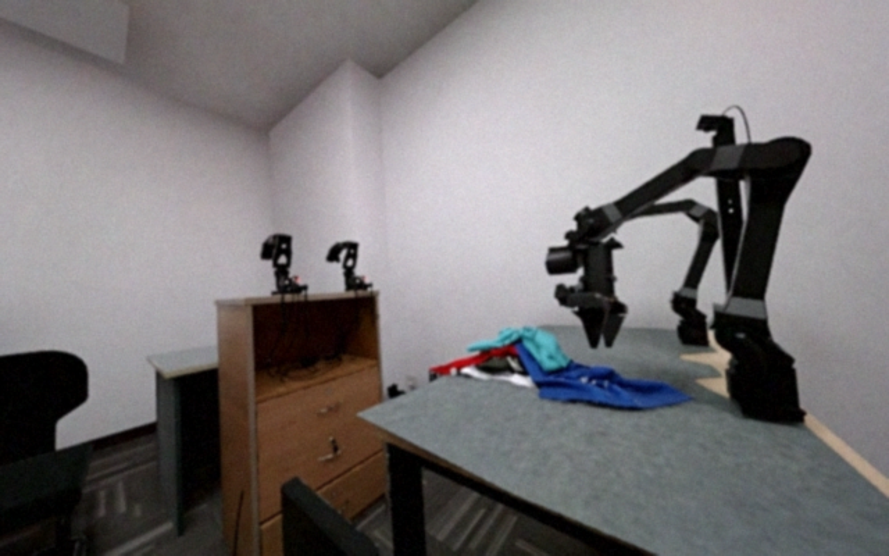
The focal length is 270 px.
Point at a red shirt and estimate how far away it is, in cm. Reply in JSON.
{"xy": [497, 352], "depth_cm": 65.7}
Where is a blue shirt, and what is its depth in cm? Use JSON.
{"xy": [570, 385], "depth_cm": 51.1}
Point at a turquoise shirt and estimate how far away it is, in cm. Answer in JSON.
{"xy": [529, 337], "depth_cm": 62.8}
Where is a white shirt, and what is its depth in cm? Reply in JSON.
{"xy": [527, 380], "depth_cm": 60.9}
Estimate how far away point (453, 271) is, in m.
1.824
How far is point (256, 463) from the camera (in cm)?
90.4
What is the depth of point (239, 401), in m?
0.966
